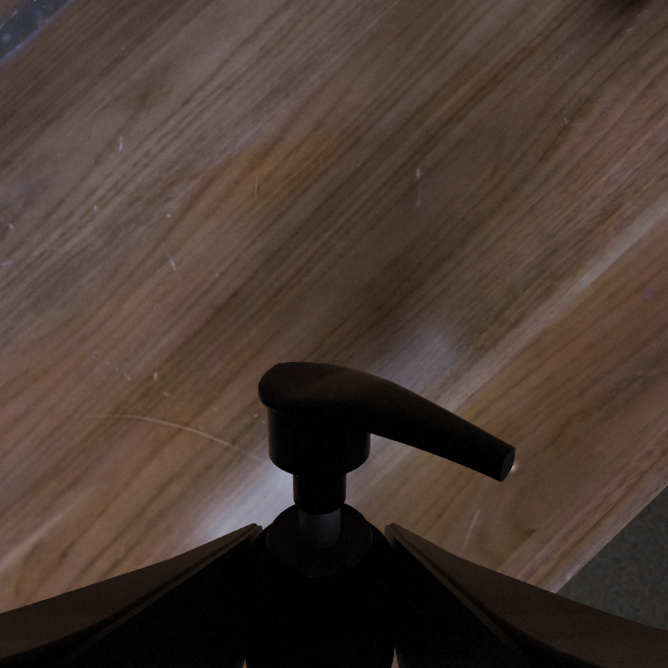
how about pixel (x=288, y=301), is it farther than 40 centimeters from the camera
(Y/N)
N
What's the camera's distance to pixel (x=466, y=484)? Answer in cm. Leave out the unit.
21.9
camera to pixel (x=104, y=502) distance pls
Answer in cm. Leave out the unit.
22.5
